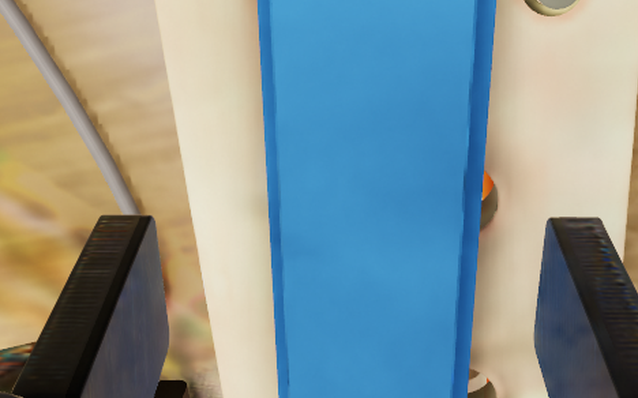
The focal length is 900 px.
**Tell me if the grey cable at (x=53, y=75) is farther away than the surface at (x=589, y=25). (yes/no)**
yes

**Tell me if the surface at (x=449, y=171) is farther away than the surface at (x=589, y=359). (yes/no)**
yes

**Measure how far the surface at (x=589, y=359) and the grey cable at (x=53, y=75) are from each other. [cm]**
21.3

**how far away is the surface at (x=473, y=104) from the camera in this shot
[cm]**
12.4

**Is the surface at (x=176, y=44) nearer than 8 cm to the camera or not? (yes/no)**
no

